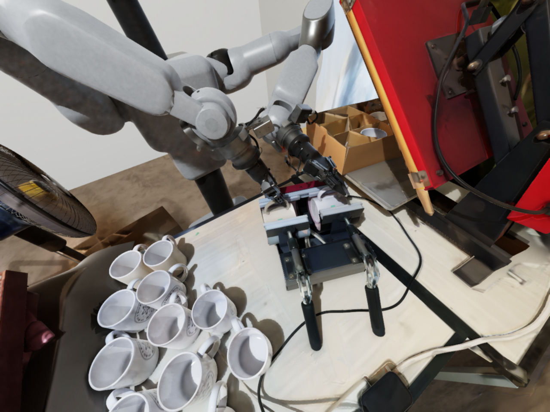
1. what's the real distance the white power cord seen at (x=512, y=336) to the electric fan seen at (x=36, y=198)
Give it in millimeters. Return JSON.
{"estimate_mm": 1278}
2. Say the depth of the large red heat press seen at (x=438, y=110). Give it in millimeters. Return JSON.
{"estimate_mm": 422}
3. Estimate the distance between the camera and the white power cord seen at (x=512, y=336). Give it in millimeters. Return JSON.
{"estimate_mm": 416}
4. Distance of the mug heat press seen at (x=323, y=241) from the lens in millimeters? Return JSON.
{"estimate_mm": 575}
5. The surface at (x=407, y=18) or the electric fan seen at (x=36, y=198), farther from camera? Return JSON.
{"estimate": "electric fan seen at (x=36, y=198)"}
